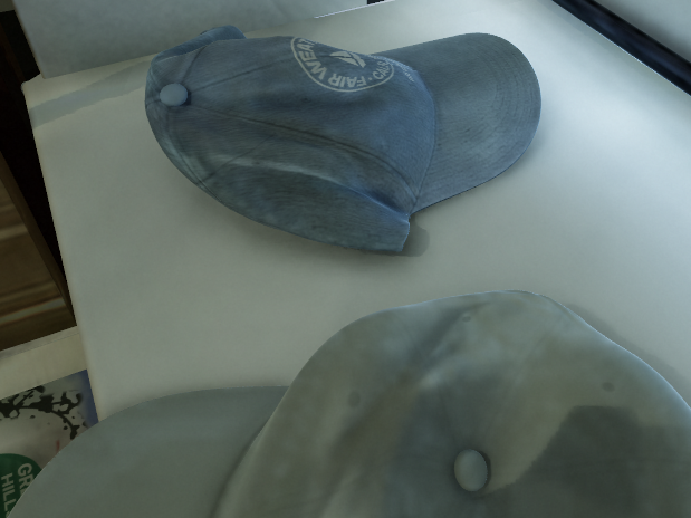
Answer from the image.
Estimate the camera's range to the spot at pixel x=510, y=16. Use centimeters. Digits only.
53.5
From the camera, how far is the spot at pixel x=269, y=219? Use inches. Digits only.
13.3
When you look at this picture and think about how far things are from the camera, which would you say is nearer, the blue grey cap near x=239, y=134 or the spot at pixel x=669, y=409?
spot at pixel x=669, y=409
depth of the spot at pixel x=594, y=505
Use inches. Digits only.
8.5
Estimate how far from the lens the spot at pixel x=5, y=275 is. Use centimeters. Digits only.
87.3
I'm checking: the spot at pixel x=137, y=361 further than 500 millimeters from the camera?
nope
